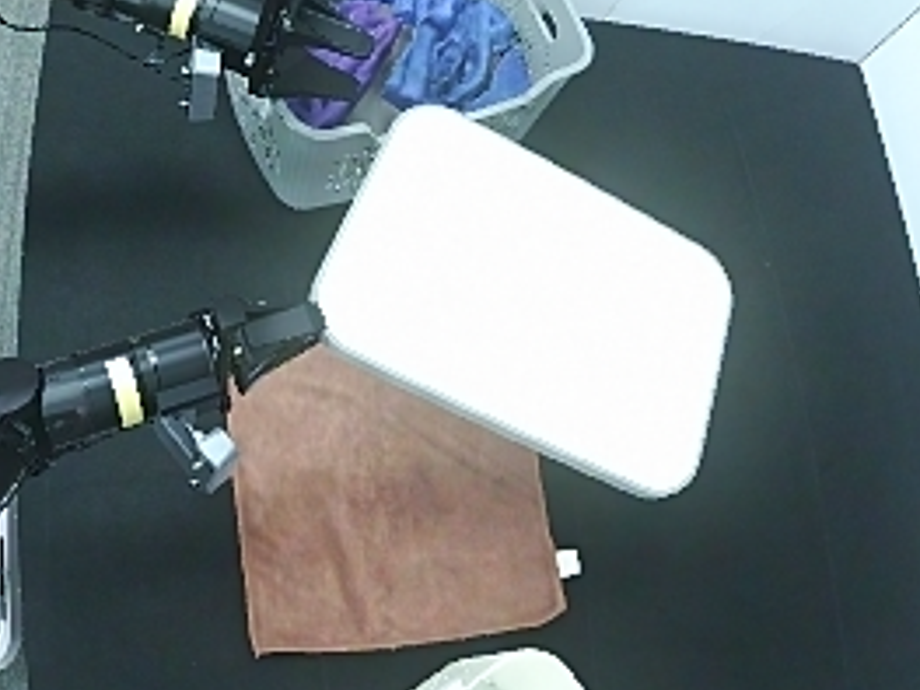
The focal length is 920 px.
Question: Could a parallel gripper set to 80 cm close around the box lid? Answer yes or no.
Answer: Yes.

Question: Which of the box lid or the blue towel at column 446, row 71 is the shorter distance from the camera?
Answer: The box lid.

